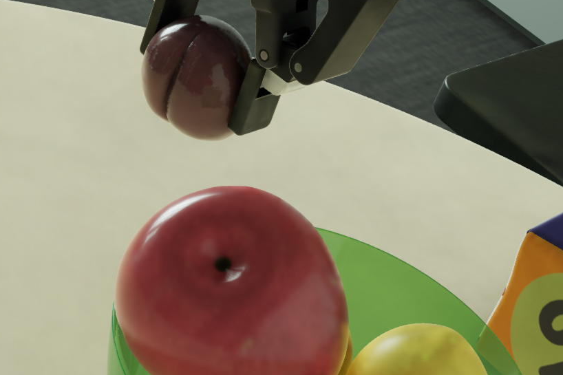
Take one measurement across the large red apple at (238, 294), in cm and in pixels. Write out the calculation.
Physical size ≈ 7.5 cm
Endpoints: (114, 294), (345, 294)
Apparent size = 345 − 114 = 231 px
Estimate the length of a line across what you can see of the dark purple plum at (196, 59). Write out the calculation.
Physical size ≈ 5.2 cm
Endpoints: (180, 133), (207, 15)
Apparent size = √((207 − 180)² + (133 − 15)²) = 121 px
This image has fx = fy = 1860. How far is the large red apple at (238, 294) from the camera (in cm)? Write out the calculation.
Distance = focal length × physical size / apparent size = 1860 × 7.5 / 231 = 60.4 cm
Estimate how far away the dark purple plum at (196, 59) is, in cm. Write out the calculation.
Distance = focal length × physical size / apparent size = 1860 × 5.2 / 121 = 79.9 cm
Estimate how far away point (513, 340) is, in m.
0.789
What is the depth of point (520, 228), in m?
0.905
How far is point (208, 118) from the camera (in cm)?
79.7
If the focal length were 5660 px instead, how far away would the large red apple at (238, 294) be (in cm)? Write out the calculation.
Distance = focal length × physical size / apparent size = 5660 × 7.5 / 231 = 183.8 cm
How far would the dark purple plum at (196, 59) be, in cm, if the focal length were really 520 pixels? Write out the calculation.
Distance = focal length × physical size / apparent size = 520 × 5.2 / 121 = 22.3 cm
